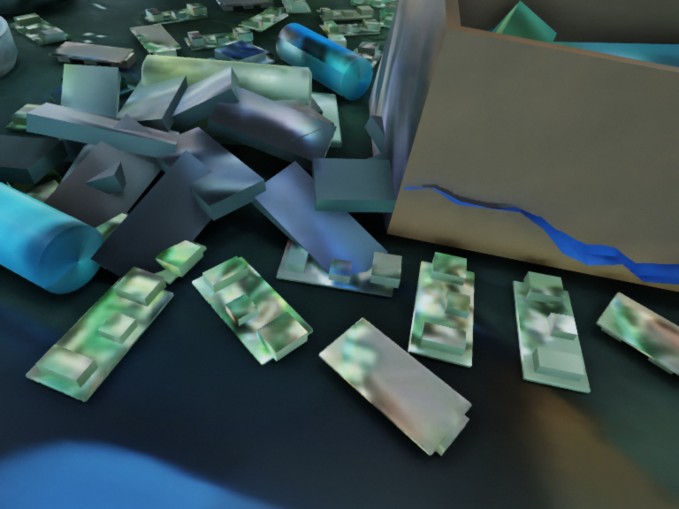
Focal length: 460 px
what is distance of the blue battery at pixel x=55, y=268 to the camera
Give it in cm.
10.3 cm
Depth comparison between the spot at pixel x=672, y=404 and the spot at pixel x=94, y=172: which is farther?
the spot at pixel x=94, y=172
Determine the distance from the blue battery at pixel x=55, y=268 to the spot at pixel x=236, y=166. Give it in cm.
5.2 cm
